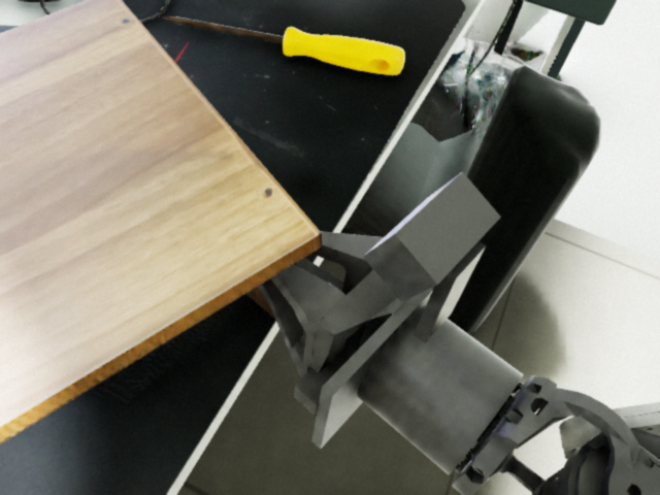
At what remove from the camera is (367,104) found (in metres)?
0.467

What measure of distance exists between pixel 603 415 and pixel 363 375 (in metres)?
0.097

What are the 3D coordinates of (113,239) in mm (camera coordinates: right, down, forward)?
(-89, -3, 229)

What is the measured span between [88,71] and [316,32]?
0.941ft

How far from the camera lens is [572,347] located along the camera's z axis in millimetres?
1212

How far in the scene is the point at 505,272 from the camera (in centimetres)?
100.1

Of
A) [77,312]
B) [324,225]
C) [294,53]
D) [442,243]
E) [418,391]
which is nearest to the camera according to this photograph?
[442,243]

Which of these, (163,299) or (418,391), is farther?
(418,391)

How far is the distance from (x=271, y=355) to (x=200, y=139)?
91.0cm

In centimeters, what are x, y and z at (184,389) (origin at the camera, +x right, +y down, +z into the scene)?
(-8.0, 7.8, 30.5)

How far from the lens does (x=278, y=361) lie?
111.9 centimetres

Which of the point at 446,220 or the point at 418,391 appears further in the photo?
the point at 418,391

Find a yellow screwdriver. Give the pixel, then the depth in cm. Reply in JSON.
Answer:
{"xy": [388, 59], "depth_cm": 47.4}

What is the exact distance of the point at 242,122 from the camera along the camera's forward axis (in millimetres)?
438

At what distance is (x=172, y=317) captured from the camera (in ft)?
0.689

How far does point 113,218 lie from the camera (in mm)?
234

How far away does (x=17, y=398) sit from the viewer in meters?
0.194

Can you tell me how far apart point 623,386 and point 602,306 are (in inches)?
7.64
